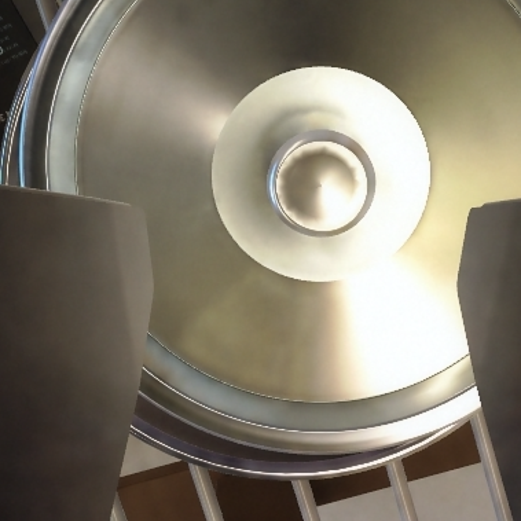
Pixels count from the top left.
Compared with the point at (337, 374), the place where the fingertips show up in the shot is higher.
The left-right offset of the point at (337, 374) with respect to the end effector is 0.007 meters to the right.
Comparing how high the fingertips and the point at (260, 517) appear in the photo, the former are higher.
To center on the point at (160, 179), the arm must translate left.
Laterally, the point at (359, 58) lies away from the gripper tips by 0.010 meters to the right.
